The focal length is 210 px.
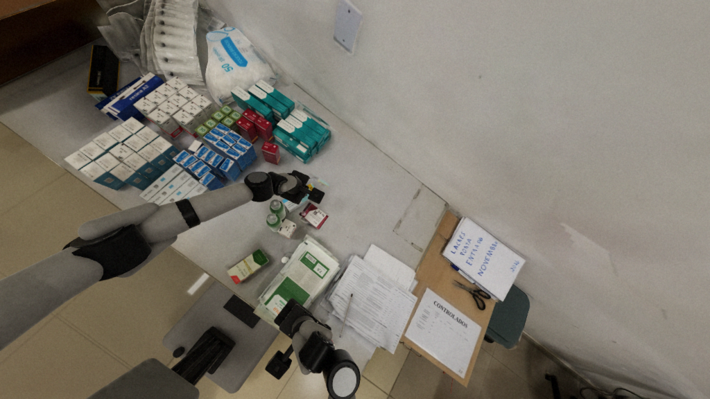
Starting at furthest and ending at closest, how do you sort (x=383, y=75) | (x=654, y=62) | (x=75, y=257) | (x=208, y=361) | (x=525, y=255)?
(x=525, y=255), (x=208, y=361), (x=383, y=75), (x=654, y=62), (x=75, y=257)

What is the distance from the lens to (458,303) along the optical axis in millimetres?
933

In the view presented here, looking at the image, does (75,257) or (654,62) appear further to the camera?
(654,62)

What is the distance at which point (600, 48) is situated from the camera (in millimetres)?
400

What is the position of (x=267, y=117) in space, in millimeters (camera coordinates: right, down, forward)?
(-323, -303, 791)

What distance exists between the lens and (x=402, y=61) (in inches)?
24.99

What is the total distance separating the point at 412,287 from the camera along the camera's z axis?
2.803 ft

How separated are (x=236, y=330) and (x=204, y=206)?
3.355ft

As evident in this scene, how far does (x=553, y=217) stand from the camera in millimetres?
744

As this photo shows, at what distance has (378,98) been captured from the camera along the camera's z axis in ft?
2.591

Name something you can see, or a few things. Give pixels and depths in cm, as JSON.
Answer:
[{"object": "dark blue box", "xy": [126, 106], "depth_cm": 71.0}, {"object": "white box", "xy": [111, 162], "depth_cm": 64.7}, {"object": "white sheet", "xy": [435, 327], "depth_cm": 87.7}]

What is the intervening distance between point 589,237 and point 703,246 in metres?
0.201

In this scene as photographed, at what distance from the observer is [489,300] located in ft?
3.188

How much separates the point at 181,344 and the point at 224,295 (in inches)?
10.81

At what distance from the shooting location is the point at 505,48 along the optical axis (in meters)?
0.478

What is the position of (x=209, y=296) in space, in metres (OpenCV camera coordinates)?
(-0.790, 0.527, 1.161)

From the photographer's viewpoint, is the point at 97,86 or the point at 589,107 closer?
the point at 589,107

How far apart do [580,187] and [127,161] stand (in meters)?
1.348
